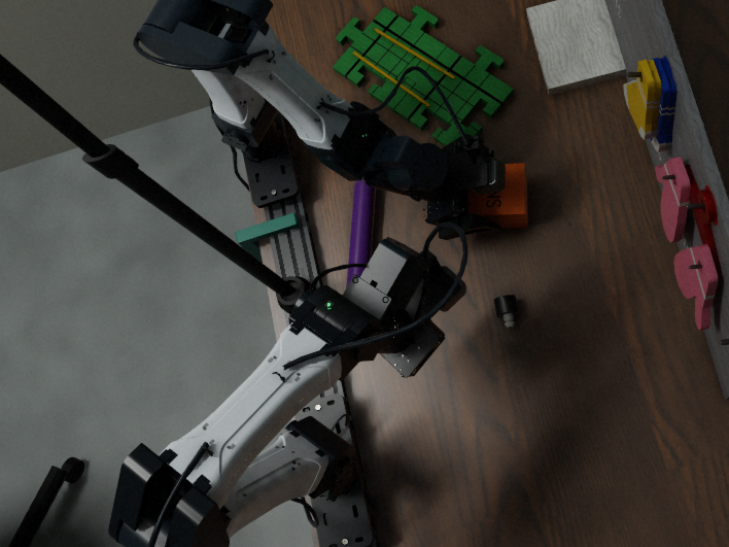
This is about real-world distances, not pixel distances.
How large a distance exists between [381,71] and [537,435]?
0.60m

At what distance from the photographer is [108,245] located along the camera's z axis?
2.25 metres

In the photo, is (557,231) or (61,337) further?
(61,337)

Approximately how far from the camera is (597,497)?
108.8cm

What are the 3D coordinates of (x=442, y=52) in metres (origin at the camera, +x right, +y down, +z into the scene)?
(0.120, -0.343, 1.312)

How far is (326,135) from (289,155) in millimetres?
268

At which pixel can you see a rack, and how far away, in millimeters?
(629, 24), 1113 millimeters

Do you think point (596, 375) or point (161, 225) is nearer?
point (596, 375)

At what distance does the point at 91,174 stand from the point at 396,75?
1.27 m

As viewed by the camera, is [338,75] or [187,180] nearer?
[338,75]

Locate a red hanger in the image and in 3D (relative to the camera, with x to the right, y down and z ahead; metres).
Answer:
(705,232), at (0.377, -0.045, 0.924)

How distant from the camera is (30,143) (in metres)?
2.30

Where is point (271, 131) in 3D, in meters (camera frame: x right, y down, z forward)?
(-0.135, -0.207, 1.250)

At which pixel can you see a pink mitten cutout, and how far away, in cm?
[702, 277], 93.8 cm

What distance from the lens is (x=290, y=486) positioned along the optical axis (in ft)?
3.11

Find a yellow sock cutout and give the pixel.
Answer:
(637, 103)

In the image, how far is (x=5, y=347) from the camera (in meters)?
2.23

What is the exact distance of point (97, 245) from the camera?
7.399ft

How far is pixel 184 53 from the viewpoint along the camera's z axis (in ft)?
3.00

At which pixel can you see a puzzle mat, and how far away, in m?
(469, 89), 1.281 m

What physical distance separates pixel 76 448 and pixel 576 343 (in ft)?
4.60

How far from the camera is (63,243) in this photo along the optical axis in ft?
7.49
